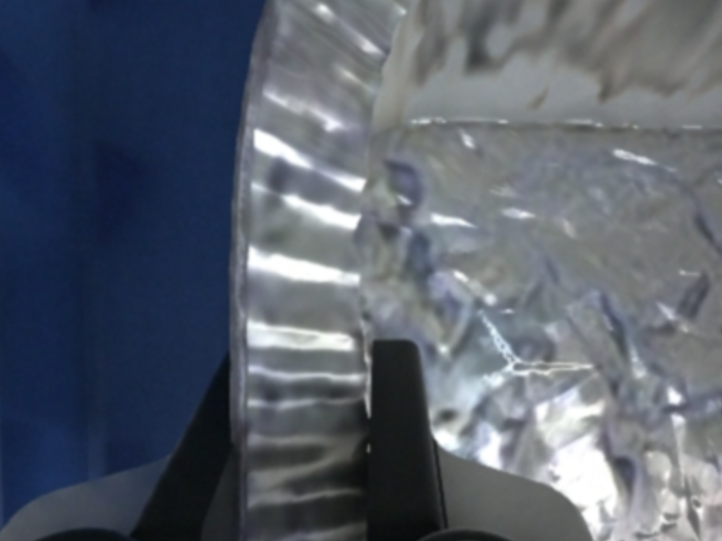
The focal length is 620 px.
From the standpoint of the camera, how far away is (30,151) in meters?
0.119

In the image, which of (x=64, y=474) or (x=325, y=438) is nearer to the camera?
(x=325, y=438)

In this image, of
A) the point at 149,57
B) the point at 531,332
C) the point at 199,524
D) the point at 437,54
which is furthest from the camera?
the point at 149,57

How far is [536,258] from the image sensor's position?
0.119 m

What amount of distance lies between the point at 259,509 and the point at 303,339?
0.057 feet

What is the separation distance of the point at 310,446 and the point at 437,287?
0.053 metres

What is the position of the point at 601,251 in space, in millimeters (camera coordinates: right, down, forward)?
(49, -4, 125)

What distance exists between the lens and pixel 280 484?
6.2 cm

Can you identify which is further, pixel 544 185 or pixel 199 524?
pixel 544 185

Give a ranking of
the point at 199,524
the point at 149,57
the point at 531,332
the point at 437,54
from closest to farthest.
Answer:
the point at 199,524 → the point at 437,54 → the point at 531,332 → the point at 149,57

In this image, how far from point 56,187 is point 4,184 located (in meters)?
0.019

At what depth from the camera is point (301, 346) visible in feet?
0.208

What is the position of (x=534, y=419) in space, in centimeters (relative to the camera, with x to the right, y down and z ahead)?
(3.4, 2.9, 11.9)

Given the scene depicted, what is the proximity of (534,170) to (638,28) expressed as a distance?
0.097 feet

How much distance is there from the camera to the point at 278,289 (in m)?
0.063

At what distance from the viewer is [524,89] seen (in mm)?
109

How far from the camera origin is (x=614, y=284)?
126 millimetres

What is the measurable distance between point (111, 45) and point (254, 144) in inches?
3.94

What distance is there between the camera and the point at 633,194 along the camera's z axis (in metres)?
0.128

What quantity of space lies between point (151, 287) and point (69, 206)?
2.4 centimetres

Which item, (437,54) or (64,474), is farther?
(64,474)

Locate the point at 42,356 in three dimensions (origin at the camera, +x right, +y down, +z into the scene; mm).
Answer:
(-61, 17, 121)

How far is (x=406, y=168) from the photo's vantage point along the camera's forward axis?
10.9 cm
